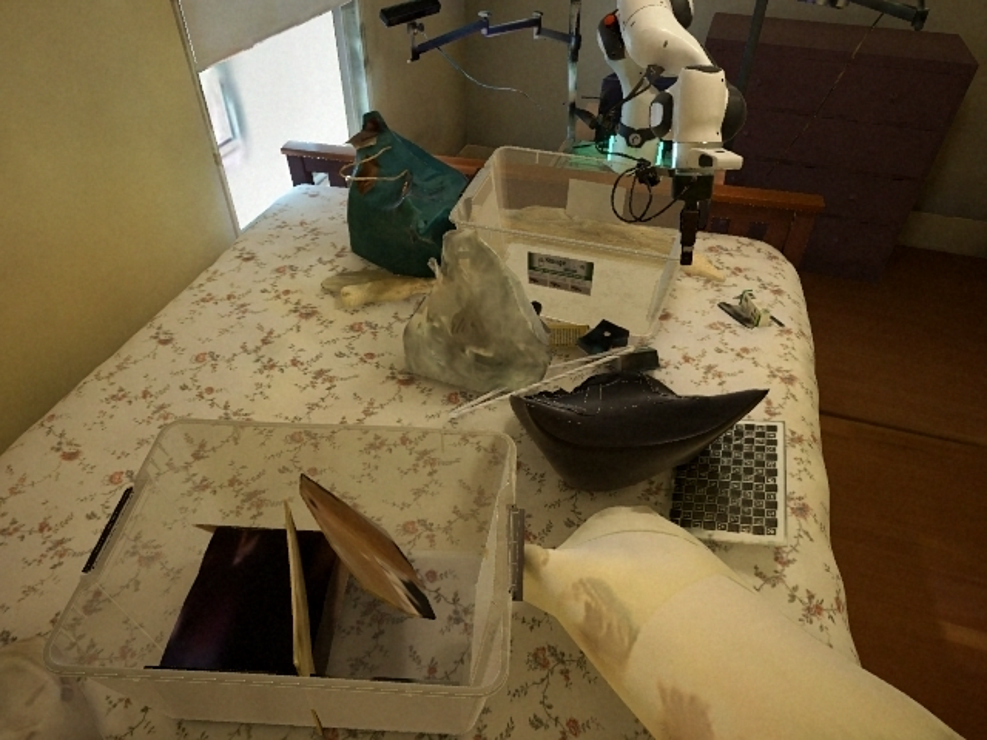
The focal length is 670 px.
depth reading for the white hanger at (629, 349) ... 1.39 m
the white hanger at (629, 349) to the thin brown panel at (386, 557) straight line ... 0.67 m
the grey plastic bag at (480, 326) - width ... 0.27 m
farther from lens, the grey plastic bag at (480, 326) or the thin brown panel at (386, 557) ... the grey plastic bag
